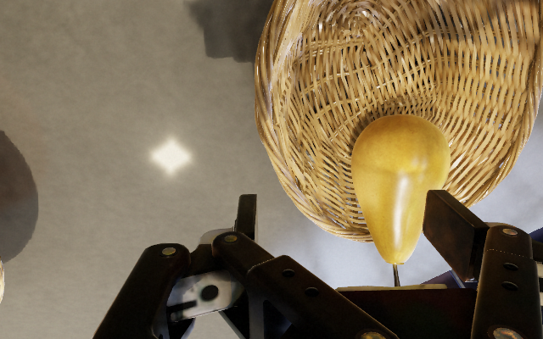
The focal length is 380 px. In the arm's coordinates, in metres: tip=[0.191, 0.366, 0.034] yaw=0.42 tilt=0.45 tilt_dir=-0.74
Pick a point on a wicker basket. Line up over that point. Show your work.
Wicker basket: pixel (300, 19)
Going straight down, the gripper lands at: (290, 103)
Gap right in the picture: about -0.001 m
Gap up in the picture: about 0.059 m
Picture right, in the arm's axes = (cos(yaw), sin(yaw)) = (cos(0.42), sin(0.42)) = (0.913, 0.408)
Picture up, in the arm's axes = (-sin(yaw), cos(yaw)) = (-0.408, 0.913)
Move = gap right * picture right + gap up * picture up = -0.001 * (0.913, 0.408) + 0.059 * (-0.408, 0.913) = (-0.025, 0.053) m
New position = tip + move = (0.191, 0.366) + (-0.025, 0.053) = (0.166, 0.419) m
Length of the move = sqrt((-0.025)^2 + 0.053^2) = 0.059 m
Already lined up (within 0.02 m)? 0.059 >= 0.02, so no
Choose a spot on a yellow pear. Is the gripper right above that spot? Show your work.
Yellow pear: pixel (402, 178)
Going straight down, the gripper lands at: (290, 103)
Gap right in the picture: about 0.062 m
Gap up in the picture: about -0.036 m
Picture right, in the arm's axes = (cos(yaw), sin(yaw)) = (cos(0.42), sin(0.42)) = (0.913, 0.408)
Picture up, in the arm's axes = (-sin(yaw), cos(yaw)) = (-0.408, 0.913)
Move = gap right * picture right + gap up * picture up = 0.062 * (0.913, 0.408) + (-0.036) * (-0.408, 0.913) = (0.071, -0.008) m
New position = tip + move = (0.191, 0.366) + (0.071, -0.008) = (0.262, 0.358) m
Length of the move = sqrt(0.071^2 + (-0.008)^2) = 0.071 m
Lined up (within 0.02 m)? 0.071 >= 0.02, so no
